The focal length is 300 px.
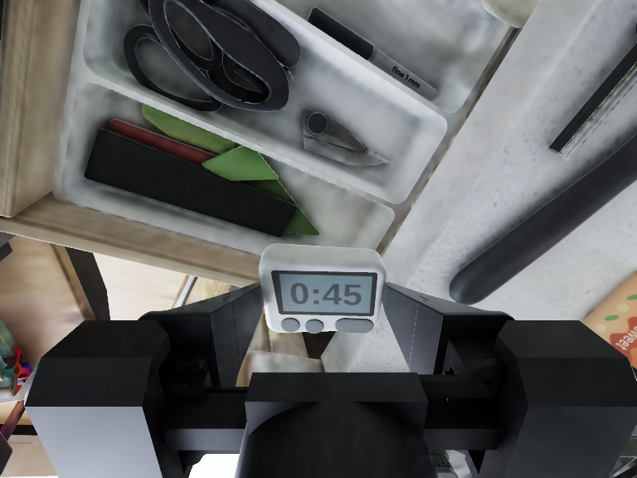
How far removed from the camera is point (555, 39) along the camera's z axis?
0.16 m

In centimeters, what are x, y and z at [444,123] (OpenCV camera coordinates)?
(11.6, -10.6, 27.9)

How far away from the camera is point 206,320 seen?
11.3 centimetres

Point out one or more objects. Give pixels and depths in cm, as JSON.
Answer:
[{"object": "black-handled utensil", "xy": [614, 178], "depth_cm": 17.7}, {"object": "black knife sheath", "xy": [158, 182], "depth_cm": 26.5}, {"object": "red knife", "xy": [158, 141], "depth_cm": 25.8}, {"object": "digital timer", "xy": [301, 285], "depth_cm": 17.2}]

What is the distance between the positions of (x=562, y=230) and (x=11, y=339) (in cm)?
50.7

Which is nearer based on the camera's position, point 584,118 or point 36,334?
point 584,118

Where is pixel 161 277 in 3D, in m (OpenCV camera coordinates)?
(-0.588, 0.144, 1.140)

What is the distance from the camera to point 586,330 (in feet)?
0.34

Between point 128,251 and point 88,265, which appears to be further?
point 88,265

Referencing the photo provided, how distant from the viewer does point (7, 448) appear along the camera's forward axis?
1.090ft

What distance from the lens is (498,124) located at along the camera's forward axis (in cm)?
17.6

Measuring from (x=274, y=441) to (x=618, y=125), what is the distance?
0.25m

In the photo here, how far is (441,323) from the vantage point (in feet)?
0.37

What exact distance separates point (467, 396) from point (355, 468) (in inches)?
2.21

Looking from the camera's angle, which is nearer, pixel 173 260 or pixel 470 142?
pixel 470 142

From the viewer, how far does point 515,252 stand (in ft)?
0.62

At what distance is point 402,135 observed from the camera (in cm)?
31.8

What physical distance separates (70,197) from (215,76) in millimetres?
145
